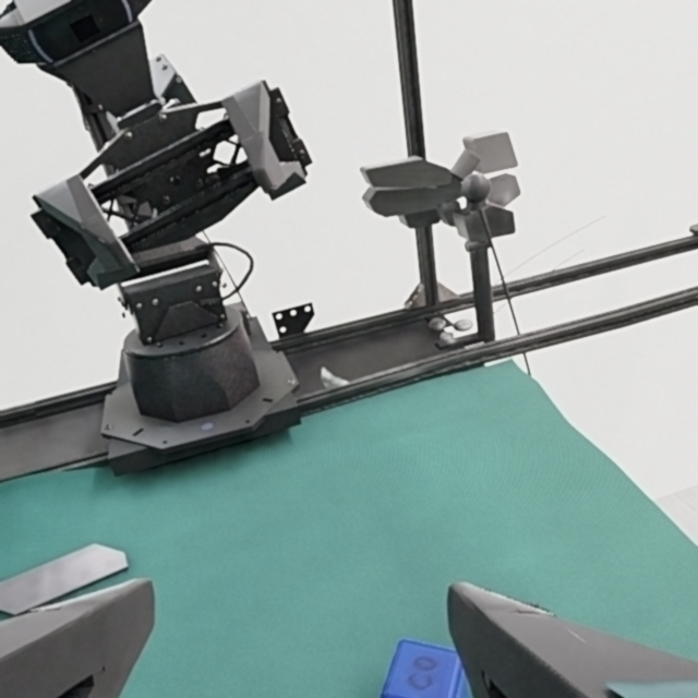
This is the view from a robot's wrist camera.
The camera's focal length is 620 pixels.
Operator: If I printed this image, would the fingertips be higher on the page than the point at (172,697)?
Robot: Yes
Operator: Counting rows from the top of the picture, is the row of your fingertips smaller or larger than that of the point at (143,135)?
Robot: Larger
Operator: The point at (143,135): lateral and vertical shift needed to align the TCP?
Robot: Left by 11cm, up by 13cm
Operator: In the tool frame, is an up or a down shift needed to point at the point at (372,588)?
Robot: Down
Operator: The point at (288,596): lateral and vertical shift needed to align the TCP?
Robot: Left by 3cm, down by 19cm
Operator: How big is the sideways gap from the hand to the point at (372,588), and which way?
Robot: Right by 3cm
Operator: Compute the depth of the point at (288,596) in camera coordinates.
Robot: 45cm
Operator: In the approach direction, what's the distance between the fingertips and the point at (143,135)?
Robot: 25cm
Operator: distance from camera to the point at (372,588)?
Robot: 45cm
